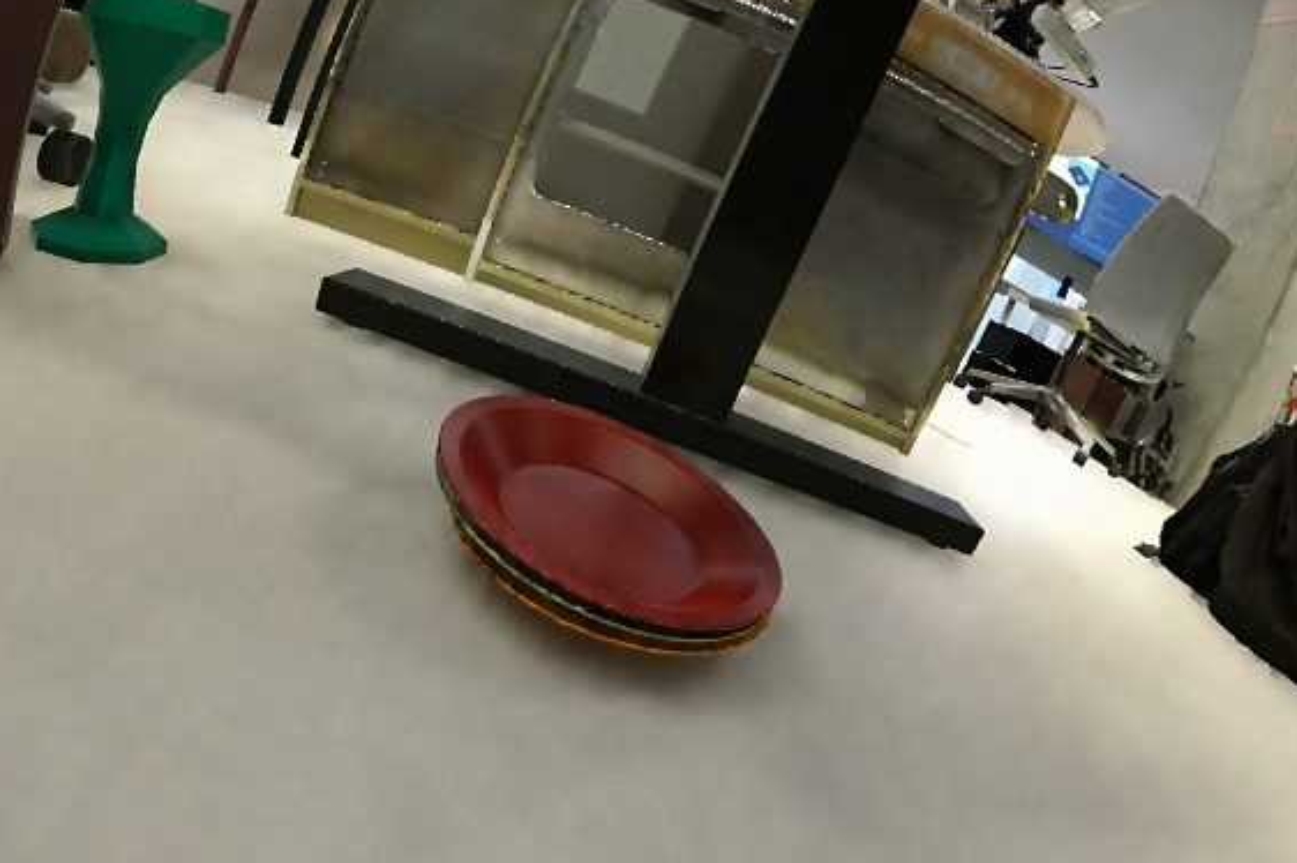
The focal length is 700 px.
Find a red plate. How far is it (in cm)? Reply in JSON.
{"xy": [608, 513], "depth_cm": 34.6}
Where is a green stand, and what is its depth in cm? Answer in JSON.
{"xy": [162, 38], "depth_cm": 33.3}
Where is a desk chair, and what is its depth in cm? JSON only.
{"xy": [1157, 259], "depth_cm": 215.0}
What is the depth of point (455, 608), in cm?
26.6
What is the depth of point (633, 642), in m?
0.258
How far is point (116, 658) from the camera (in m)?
0.154
